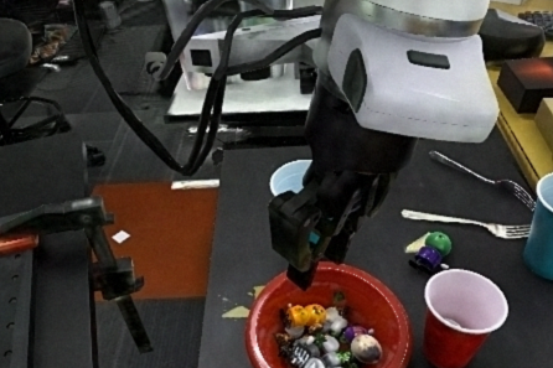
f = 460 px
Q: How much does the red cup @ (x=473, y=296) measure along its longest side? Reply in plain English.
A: It's 106 millimeters long.
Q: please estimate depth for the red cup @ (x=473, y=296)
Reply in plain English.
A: 498 millimeters.
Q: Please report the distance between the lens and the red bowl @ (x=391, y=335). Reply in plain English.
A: Its depth is about 507 millimeters.
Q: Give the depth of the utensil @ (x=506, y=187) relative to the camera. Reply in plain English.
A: The depth is 719 millimeters.
